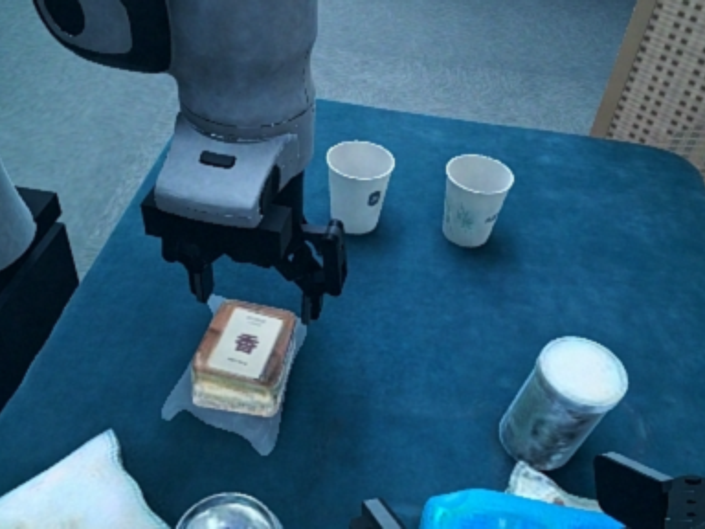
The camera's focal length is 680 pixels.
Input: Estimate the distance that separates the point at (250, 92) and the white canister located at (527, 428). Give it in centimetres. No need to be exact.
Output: approximately 33 cm
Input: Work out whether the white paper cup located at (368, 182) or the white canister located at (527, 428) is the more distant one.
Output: the white paper cup
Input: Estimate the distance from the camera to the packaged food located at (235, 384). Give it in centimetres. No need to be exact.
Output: approximately 56 cm
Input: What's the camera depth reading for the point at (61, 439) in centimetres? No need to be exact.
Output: approximately 54 cm
